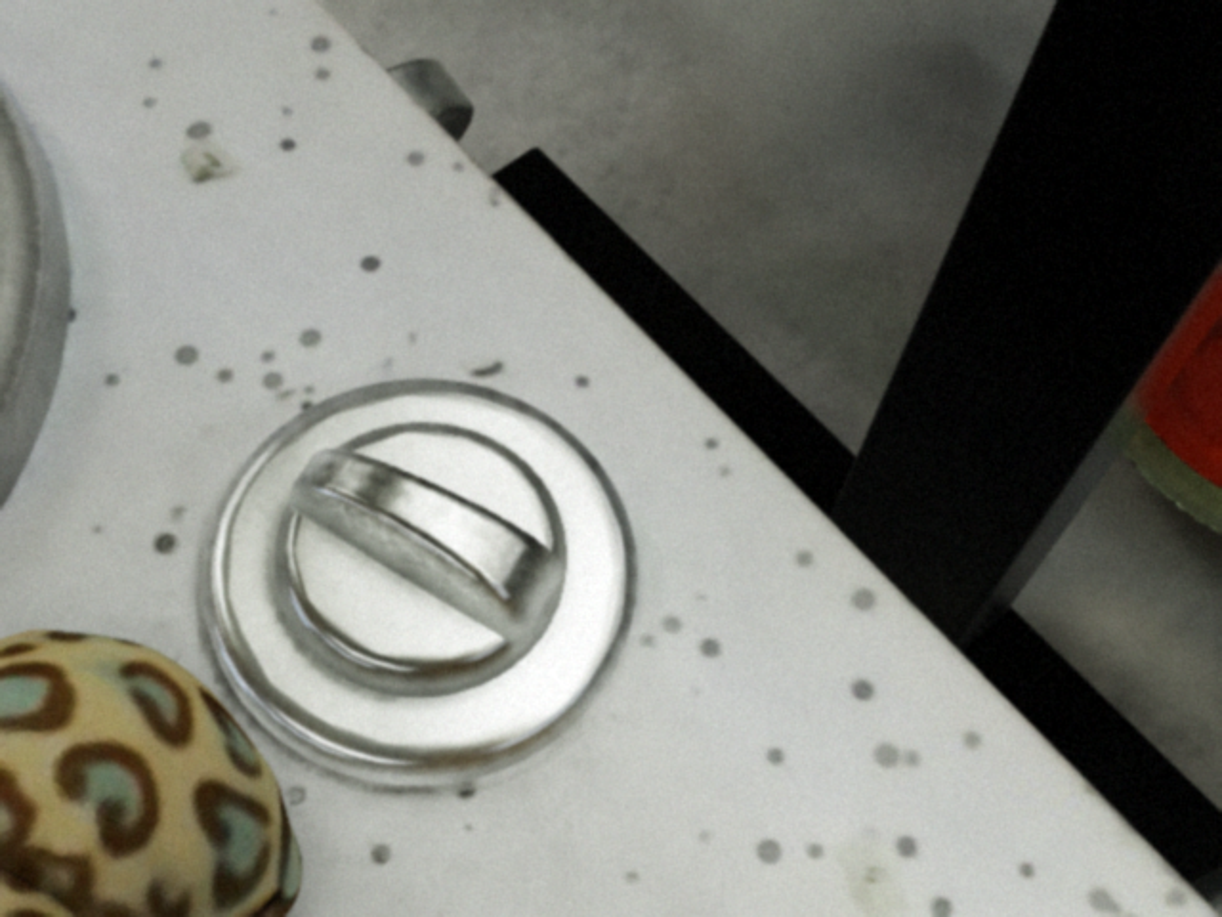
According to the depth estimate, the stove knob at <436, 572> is 0.205 metres from the camera.
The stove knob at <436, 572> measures 0.035 metres across.
